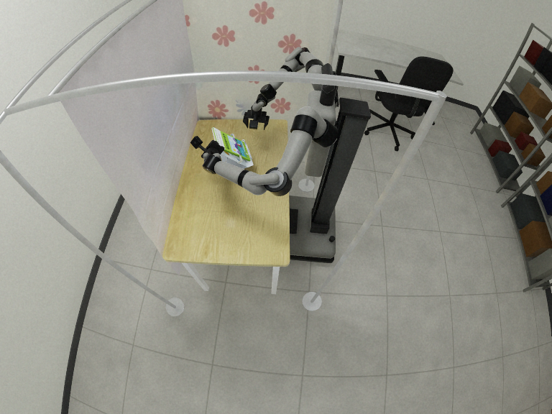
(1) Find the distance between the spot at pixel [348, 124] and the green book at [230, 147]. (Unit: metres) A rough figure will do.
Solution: 0.6 m
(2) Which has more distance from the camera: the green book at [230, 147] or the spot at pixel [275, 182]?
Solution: the green book at [230, 147]
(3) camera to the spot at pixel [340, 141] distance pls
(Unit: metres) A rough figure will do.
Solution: 1.2 m
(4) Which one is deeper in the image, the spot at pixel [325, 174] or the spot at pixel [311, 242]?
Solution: the spot at pixel [311, 242]
